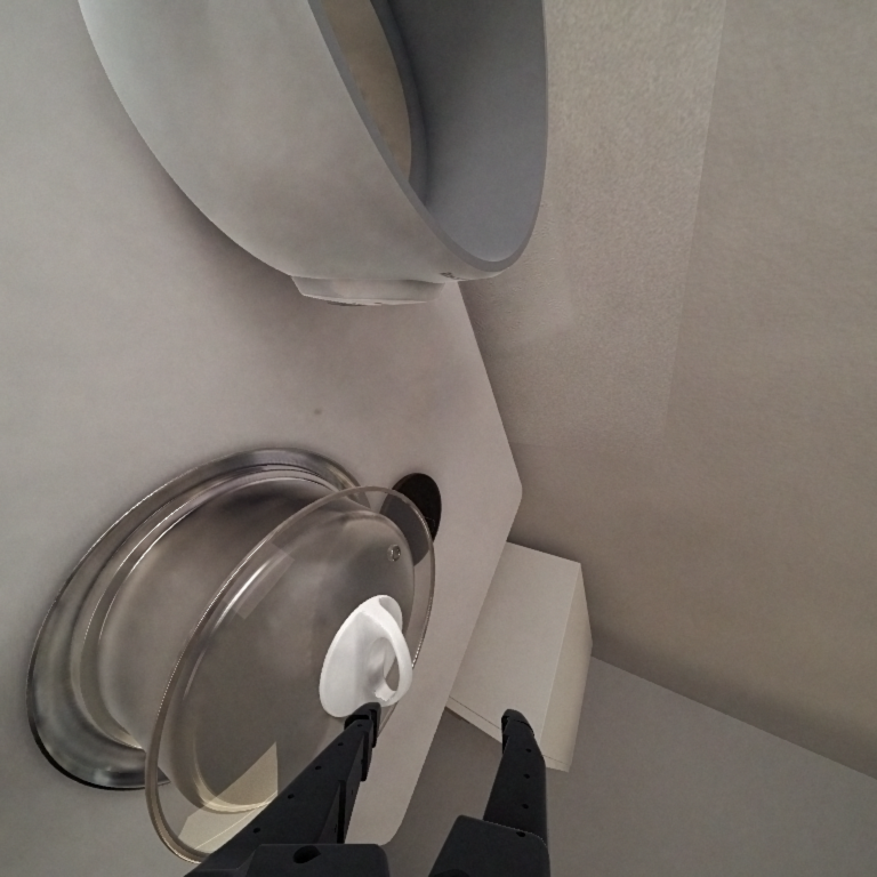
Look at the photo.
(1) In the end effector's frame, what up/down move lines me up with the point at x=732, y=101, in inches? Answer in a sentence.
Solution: Go 14.5 inches up.
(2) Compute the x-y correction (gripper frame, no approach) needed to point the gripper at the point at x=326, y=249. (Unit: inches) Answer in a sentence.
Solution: Shift it 1.8 inches left and 7.8 inches up.
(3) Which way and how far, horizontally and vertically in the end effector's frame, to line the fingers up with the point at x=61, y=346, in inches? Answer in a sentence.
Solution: The gripper should go 7.1 inches left and 6.1 inches up.
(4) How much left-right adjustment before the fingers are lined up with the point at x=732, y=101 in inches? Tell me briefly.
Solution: 9.0 inches right, more or less.
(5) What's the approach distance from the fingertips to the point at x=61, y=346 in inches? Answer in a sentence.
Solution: I'd say 0.8 inches.
